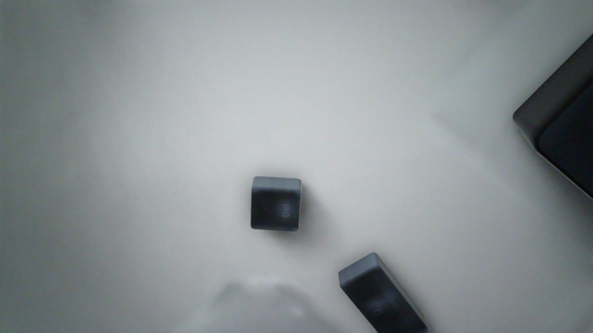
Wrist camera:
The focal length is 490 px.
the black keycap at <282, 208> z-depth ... 15.7 centimetres
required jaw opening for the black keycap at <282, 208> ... 1.6 centimetres
